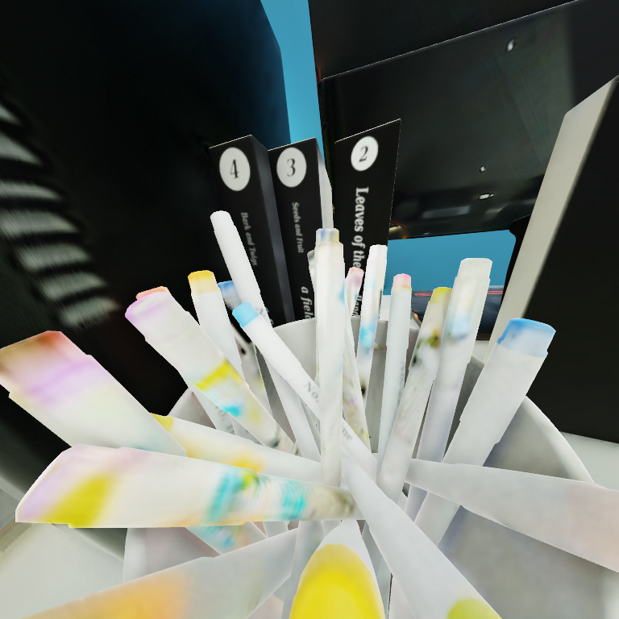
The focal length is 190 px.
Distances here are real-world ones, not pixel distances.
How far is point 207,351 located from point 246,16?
0.25 meters

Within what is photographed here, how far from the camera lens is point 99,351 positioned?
53mm

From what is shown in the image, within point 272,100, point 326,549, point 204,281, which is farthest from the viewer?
point 272,100

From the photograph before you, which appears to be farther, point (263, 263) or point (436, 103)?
point (436, 103)

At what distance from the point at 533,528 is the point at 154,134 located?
0.476 ft

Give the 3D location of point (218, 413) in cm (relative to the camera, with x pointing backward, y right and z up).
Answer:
(-6.9, -3.4, -3.9)

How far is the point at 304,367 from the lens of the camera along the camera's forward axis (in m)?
0.12

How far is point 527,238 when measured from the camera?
116mm

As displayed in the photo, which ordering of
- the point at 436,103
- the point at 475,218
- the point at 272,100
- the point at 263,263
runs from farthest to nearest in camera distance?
the point at 475,218, the point at 436,103, the point at 272,100, the point at 263,263

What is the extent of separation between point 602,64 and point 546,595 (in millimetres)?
394

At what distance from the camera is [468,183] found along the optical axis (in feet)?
0.77

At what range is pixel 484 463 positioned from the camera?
0.06 metres

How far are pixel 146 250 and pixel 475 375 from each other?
125 mm

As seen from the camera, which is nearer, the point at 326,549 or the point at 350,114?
the point at 326,549

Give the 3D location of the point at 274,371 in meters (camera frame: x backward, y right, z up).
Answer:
(-0.085, -0.016, -0.028)

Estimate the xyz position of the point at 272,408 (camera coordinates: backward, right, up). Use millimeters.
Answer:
(-108, -21, -58)

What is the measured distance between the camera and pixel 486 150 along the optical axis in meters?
0.22

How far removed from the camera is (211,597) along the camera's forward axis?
2.4 centimetres

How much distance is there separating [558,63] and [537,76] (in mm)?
15

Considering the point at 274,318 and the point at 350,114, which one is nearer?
the point at 274,318

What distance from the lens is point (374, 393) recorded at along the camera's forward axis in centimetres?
11.3

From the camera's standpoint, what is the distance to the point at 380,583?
0.230 feet

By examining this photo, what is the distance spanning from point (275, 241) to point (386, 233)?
0.07m
